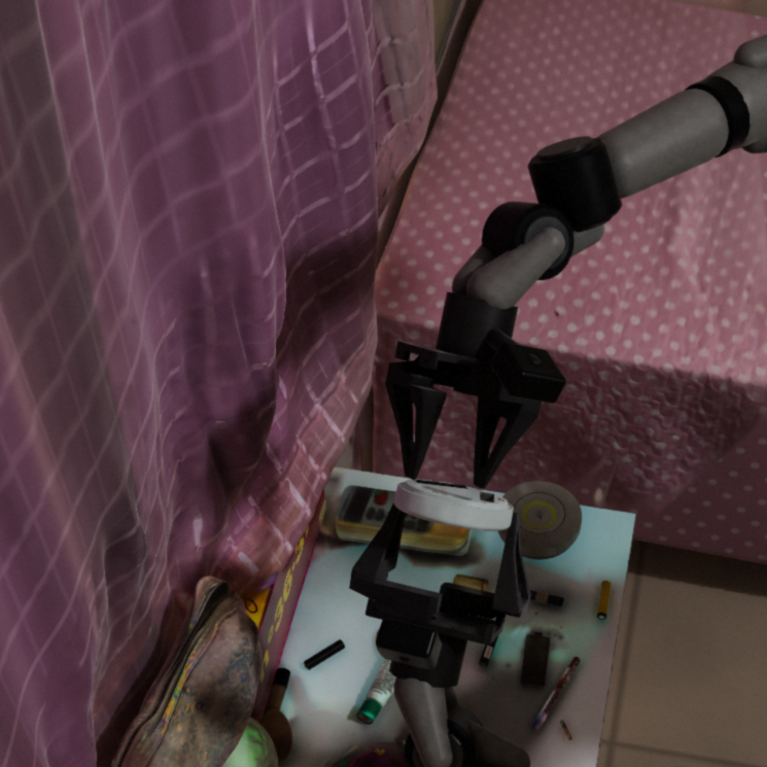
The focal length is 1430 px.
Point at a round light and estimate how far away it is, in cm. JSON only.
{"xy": [495, 508], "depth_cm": 108.8}
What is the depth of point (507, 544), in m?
1.114
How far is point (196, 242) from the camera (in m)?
1.114
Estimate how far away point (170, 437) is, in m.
1.205
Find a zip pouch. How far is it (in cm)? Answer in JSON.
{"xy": [170, 763], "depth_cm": 115.9}
